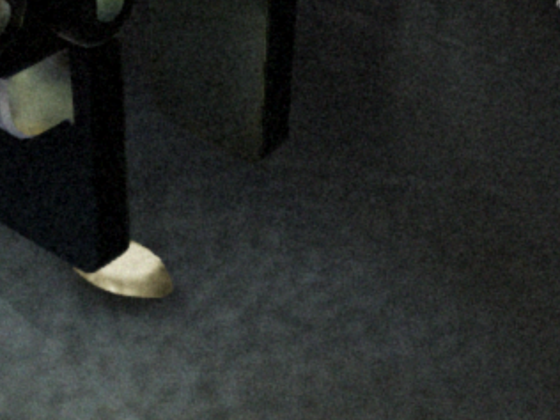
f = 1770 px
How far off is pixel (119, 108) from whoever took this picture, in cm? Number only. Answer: 22.5
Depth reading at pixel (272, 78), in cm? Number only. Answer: 25.2
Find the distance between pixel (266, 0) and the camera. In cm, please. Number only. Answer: 24.3
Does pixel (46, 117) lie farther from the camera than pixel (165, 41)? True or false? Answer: false
